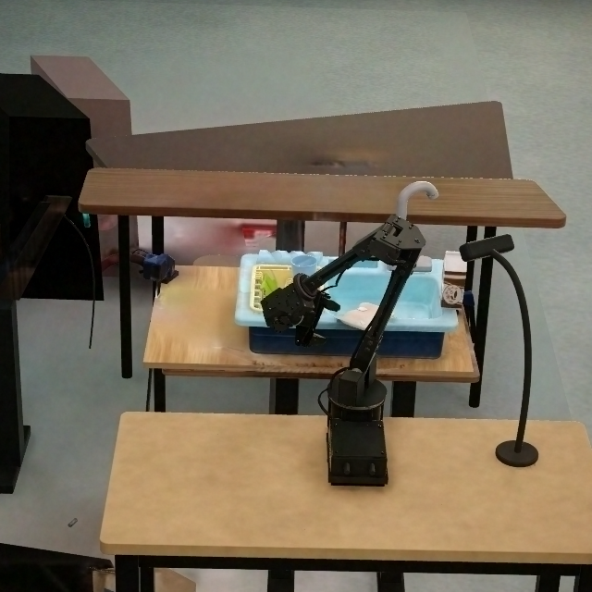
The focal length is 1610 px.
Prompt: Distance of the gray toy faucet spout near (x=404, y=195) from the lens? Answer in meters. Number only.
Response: 2.99

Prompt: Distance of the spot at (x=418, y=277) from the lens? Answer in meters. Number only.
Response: 3.02

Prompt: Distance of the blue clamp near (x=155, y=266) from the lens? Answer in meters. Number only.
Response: 3.05

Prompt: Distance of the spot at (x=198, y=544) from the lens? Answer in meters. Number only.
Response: 2.44

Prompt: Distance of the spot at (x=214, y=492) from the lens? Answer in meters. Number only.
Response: 2.56

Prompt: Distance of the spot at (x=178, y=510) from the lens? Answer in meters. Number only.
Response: 2.52

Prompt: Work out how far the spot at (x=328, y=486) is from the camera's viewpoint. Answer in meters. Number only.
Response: 2.59

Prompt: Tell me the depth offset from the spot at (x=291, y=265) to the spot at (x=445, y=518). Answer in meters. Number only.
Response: -0.44

